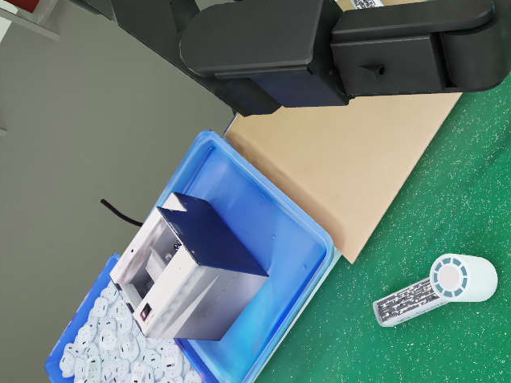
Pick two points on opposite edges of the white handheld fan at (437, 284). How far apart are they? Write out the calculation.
Physical size ≈ 14.7 cm
Edges: (376, 301), (494, 269)
Size in pixels = √((494 − 376)² + (301 − 269)²) = 122 px
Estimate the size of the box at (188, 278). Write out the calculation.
Physical size ≈ 18.4 cm
Edges: (134, 237), (238, 316)
Size in pixels = √((238 − 134)² + (316 − 237)²) = 131 px
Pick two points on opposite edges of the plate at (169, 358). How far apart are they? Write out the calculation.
Physical size ≈ 3.6 cm
Edges: (169, 370), (171, 345)
Size in pixels = √((171 − 169)² + (370 − 345)²) = 25 px
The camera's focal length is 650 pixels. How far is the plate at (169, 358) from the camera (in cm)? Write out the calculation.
Distance from the camera = focal length × physical size ÷ size in pixels = 650 × 3.6 ÷ 25 = 93.6 cm
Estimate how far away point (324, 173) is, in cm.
91.0
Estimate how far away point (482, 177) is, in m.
0.797
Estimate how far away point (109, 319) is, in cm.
106.0
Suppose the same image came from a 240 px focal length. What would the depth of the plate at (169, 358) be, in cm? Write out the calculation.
Distance from the camera = focal length × physical size ÷ size in pixels = 240 × 3.6 ÷ 25 = 34.6 cm
